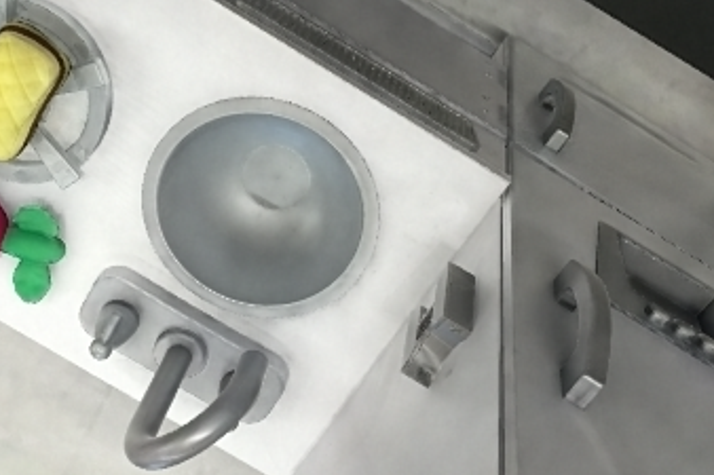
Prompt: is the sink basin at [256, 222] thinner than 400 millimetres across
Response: Yes.

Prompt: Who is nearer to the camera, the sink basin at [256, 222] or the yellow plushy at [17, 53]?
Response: yellow plushy

